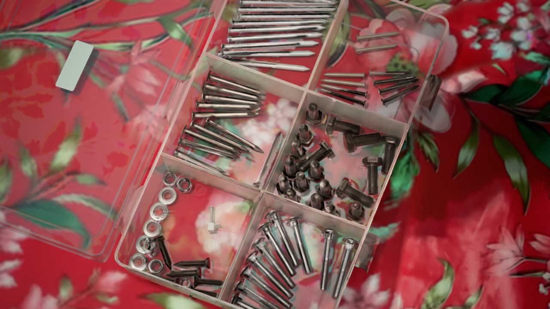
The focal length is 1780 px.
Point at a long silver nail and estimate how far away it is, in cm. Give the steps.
Location: (263, 29)
Endpoints: (228, 30), (322, 29)
Apparent size = √((322 − 228)² + (30 − 29)²) = 94 px
Actual size ≈ 6.5 cm
Depth = focal length × actual size ÷ apparent size = 1780 × 6.5 ÷ 94 = 123.1 cm
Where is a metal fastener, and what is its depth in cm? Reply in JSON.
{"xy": [314, 169], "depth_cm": 117.3}
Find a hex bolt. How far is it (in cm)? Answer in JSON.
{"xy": [319, 156], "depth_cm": 119.1}
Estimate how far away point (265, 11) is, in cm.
123.2
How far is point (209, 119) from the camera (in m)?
1.208
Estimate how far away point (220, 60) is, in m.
1.194
